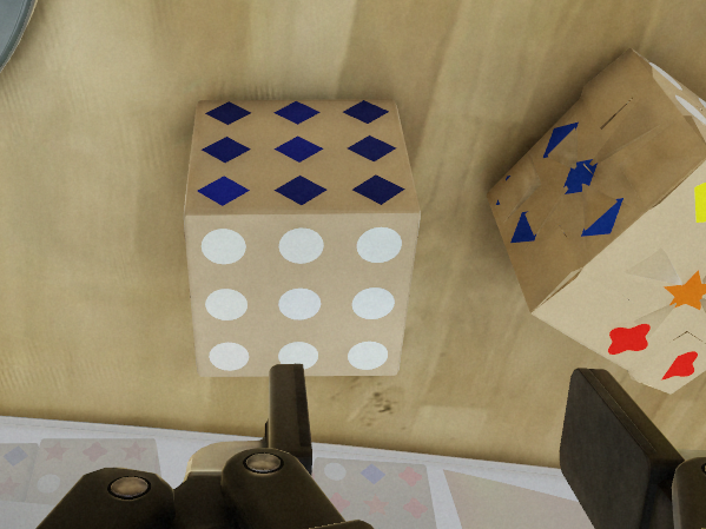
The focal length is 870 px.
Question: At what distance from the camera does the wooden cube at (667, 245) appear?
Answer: 207 millimeters.

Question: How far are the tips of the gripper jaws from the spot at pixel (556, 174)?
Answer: 99 millimeters.

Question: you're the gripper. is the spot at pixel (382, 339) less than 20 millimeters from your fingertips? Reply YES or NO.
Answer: NO.

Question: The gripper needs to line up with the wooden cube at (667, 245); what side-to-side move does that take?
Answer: Right 62 millimeters.

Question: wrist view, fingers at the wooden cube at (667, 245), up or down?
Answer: Up.

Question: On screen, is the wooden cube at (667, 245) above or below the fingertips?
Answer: Above.

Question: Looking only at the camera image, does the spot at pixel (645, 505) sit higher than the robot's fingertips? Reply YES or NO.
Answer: NO.

